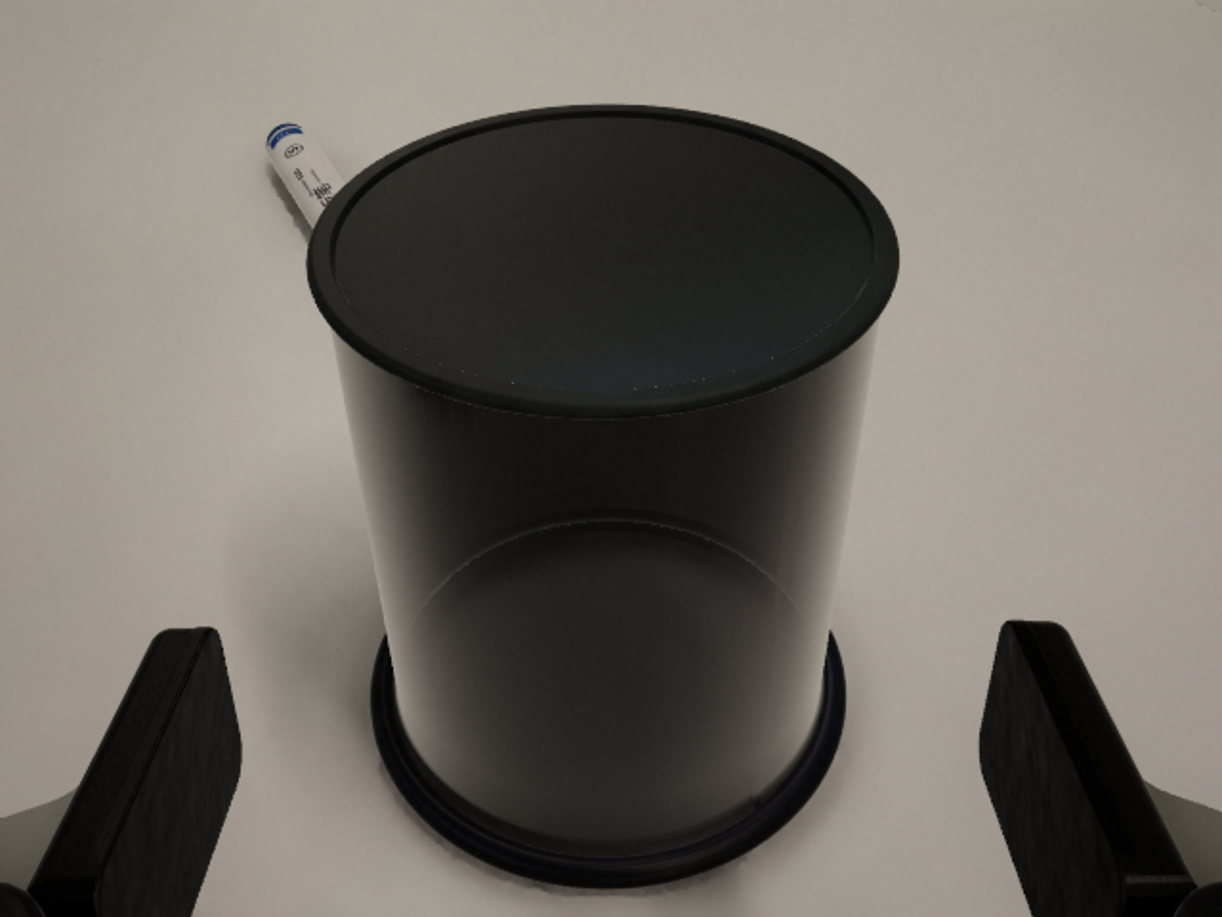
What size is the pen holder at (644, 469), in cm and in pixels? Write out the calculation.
True span ≈ 12.9 cm
Opposite edges: (580, 105), (691, 876)
Apparent span = √((691 − 580)² + (876 − 105)²) = 779 px
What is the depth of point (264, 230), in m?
0.38
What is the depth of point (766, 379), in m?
0.15
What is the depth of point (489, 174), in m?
0.19
